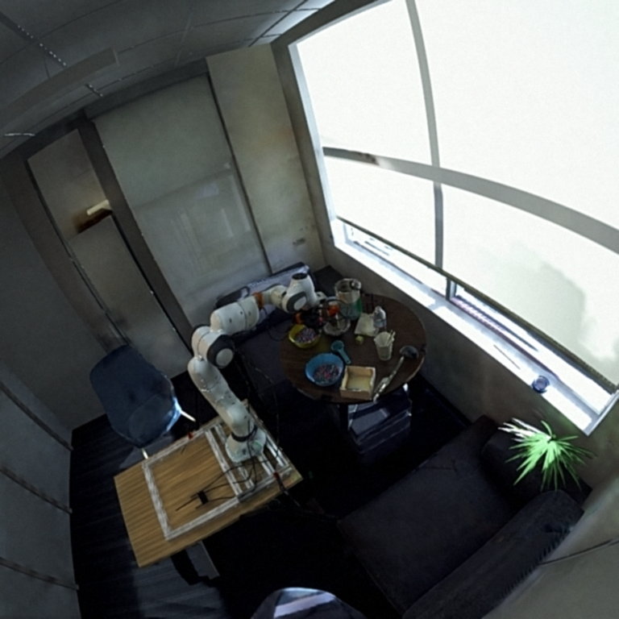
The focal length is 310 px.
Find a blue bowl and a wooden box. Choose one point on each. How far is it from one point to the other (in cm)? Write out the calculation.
Blue bowl: pixel (327, 360), depth ≈ 147.5 cm
Wooden box: pixel (359, 381), depth ≈ 137.2 cm
Offset across the image ≈ 16.3 cm
Depth offset = 147.5 − 137.2 = 10.3 cm
Straight-line distance = √(offset across the image² + depth offset²) = √(16.3² + 10.3²) = 19.3 cm
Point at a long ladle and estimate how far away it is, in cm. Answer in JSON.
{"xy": [408, 350], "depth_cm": 136.2}
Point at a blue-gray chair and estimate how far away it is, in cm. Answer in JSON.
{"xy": [150, 396], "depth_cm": 256.5}
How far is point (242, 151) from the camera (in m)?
2.33
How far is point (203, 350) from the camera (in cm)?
104.7
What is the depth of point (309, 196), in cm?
279.4
